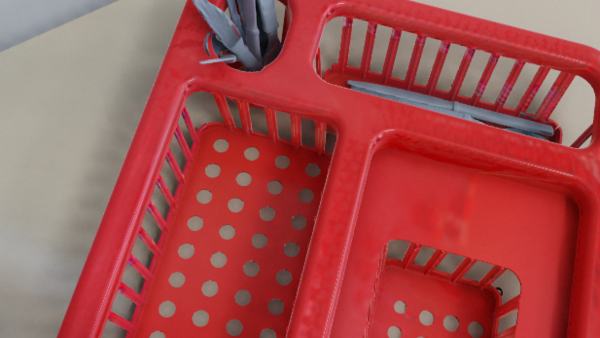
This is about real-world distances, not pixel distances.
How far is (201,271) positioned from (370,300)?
10.8 centimetres

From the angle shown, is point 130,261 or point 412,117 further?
point 412,117

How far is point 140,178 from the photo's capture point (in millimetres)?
366

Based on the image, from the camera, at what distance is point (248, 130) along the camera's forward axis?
0.443 m

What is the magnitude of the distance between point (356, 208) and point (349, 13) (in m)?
0.130

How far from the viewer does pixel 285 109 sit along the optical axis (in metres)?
0.396

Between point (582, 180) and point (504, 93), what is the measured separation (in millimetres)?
90

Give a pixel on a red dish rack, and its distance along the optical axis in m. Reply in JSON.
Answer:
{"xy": [421, 153], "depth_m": 0.402}

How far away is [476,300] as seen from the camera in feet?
1.395

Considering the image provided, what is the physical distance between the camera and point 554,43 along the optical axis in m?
0.420

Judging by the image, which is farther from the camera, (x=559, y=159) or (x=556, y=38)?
(x=556, y=38)

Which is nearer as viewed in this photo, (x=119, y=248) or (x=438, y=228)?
(x=119, y=248)

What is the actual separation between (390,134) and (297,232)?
0.090 metres

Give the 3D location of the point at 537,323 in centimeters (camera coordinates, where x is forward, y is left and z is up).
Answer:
(37.6, -13.0, -8.5)

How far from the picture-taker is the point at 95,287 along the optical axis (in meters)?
0.343

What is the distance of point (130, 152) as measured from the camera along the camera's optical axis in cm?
37.2

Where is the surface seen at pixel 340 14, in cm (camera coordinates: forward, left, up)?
(42.5, -2.5, 9.6)

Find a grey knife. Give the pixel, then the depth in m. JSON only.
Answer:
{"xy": [230, 35], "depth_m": 0.406}

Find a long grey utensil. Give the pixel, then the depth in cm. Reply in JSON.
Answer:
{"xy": [487, 117], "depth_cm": 46.2}

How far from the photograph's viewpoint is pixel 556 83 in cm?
43.5
